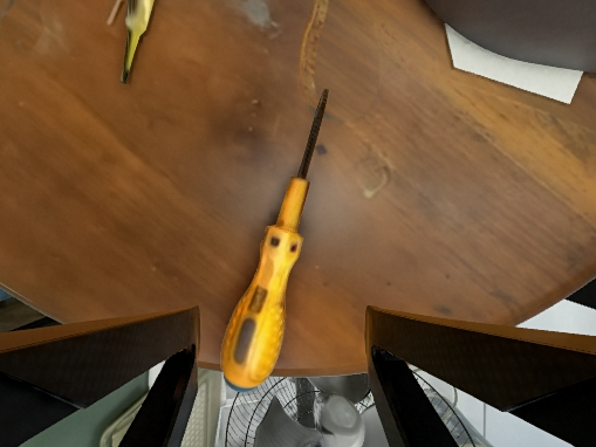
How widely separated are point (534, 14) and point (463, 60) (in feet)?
0.098

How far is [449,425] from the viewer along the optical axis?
787 mm

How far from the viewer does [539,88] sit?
0.154m

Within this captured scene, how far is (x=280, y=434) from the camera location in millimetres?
414

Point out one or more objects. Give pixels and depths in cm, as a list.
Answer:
- small tester screwdriver (139, 6): 11.3 cm
- small yellow screwdriver (264, 331): 12.5 cm
- white paper slip (481, 60): 14.8 cm

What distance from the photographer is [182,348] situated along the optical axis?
0.195 ft

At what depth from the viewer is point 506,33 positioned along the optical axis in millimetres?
133

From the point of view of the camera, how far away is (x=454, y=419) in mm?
812

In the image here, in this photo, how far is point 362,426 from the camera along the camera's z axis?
1.354 feet

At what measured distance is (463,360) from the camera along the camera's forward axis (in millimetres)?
42

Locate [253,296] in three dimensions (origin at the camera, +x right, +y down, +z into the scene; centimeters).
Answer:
(-2.5, 3.6, 12.9)

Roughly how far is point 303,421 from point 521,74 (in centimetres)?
64.1

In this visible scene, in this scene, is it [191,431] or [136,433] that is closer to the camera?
[136,433]

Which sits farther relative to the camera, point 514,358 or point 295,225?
point 295,225

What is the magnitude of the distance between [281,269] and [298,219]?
0.027 meters

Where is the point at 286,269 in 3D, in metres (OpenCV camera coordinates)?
(-0.009, 0.023, 0.132)

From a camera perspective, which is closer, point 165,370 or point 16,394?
point 16,394

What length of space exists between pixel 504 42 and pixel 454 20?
1.06 inches
